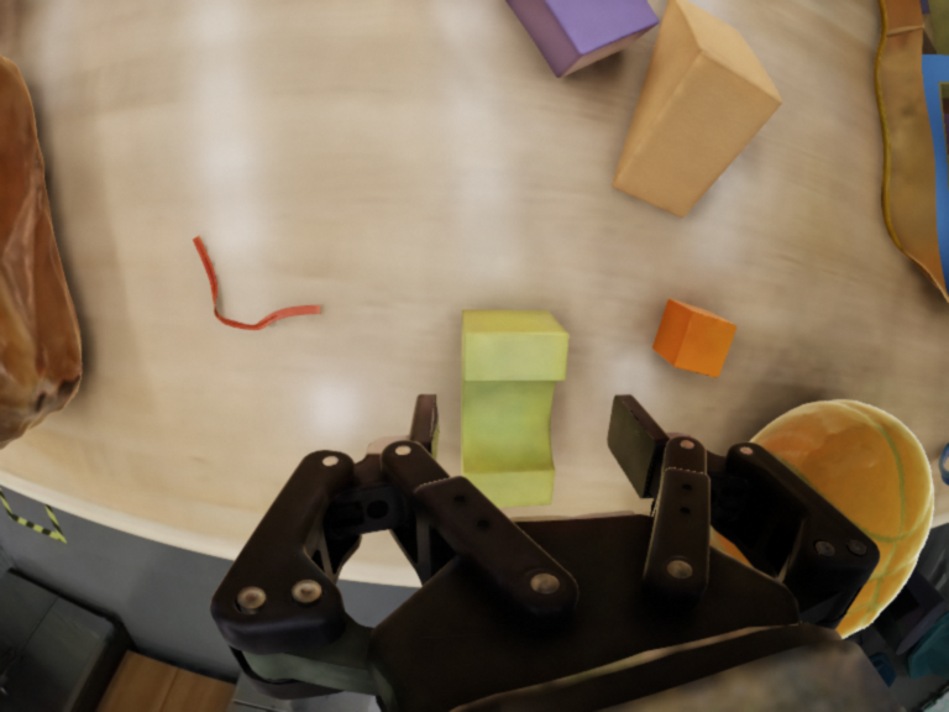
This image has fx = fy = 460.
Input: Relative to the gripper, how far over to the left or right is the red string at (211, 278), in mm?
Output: 134 left
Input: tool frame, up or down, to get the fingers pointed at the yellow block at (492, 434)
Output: down
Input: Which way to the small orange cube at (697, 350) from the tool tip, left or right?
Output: right
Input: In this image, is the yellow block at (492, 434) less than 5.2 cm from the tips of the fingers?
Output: Yes.
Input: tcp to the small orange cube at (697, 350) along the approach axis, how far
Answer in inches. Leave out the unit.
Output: 0.5
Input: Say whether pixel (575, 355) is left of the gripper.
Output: No.
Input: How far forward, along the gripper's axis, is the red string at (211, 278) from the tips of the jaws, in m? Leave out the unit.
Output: 0.035
